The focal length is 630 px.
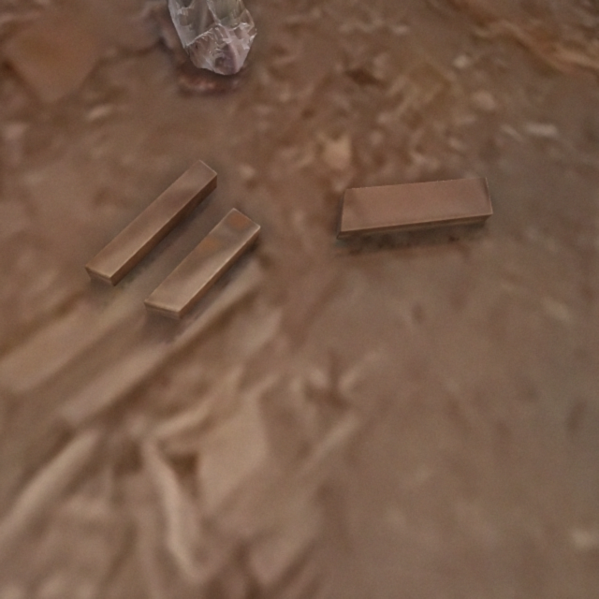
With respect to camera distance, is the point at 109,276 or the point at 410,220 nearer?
the point at 109,276

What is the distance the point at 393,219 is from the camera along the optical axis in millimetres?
201

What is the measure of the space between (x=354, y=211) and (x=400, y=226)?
0.016m

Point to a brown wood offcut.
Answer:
(472, 205)

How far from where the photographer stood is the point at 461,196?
0.207 metres

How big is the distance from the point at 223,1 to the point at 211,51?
0.021m

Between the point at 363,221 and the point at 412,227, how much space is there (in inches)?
0.70

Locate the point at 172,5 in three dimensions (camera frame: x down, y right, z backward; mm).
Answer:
(-100, -43, -214)

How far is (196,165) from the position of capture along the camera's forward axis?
195 mm

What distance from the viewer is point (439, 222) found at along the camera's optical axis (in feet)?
0.673

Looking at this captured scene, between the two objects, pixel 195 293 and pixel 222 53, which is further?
pixel 222 53

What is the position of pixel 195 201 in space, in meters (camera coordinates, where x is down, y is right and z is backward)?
(-0.031, -0.033, -0.195)

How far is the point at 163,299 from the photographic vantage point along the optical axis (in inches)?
7.09

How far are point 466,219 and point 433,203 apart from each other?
13 mm

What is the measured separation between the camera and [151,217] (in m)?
0.188

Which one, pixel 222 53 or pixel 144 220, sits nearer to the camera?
pixel 144 220

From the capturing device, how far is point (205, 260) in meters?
0.185

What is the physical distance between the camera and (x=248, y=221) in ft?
0.626
